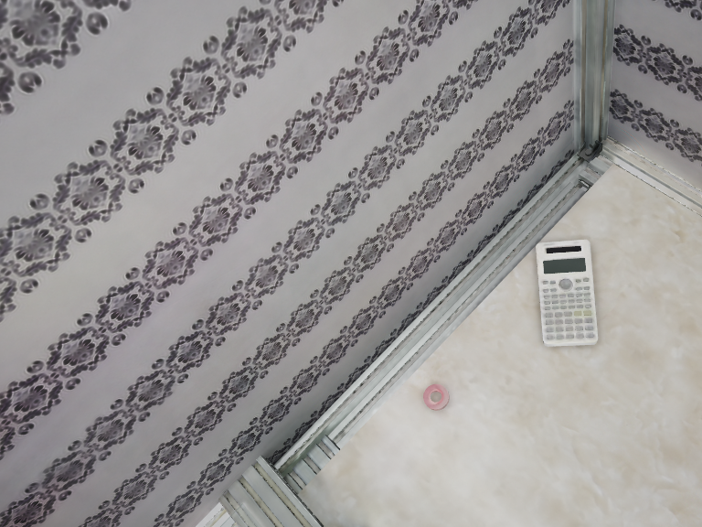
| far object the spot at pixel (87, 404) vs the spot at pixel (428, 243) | spot at pixel (428, 243) |
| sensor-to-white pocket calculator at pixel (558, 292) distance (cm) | 105.2 |
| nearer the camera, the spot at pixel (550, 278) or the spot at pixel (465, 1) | spot at pixel (465, 1) |
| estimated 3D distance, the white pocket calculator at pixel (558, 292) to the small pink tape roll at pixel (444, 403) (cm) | 23.1 |
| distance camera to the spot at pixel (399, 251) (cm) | 100.2 |
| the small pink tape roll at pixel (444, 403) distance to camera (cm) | 103.3 |
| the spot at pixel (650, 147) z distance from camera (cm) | 110.8 |
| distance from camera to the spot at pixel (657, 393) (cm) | 96.8 |
